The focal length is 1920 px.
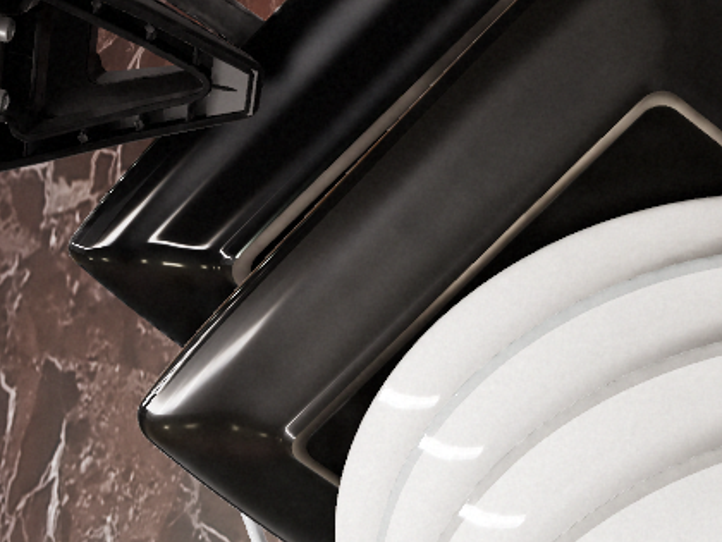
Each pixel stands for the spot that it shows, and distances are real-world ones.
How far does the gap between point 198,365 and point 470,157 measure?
0.307 ft

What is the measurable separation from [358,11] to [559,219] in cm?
8.2

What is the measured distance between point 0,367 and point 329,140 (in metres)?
0.444

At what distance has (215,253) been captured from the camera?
547 mm

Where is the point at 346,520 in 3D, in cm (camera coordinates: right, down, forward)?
(-0.4, 6.6, 51.7)

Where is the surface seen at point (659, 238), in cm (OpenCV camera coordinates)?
(7.2, -0.8, 47.5)

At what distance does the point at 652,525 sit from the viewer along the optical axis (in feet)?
1.438

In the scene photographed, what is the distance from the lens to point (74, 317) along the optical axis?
905 mm

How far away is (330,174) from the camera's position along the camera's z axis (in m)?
0.529

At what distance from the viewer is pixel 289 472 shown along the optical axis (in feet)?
1.705

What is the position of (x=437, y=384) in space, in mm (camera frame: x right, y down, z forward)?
(19, 28, 490)

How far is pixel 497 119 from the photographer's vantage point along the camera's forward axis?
0.473m

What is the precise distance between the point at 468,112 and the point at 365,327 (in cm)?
6.3

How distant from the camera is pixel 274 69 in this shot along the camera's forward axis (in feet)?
1.728

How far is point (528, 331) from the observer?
1.558ft

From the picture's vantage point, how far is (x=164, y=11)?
50.3 centimetres
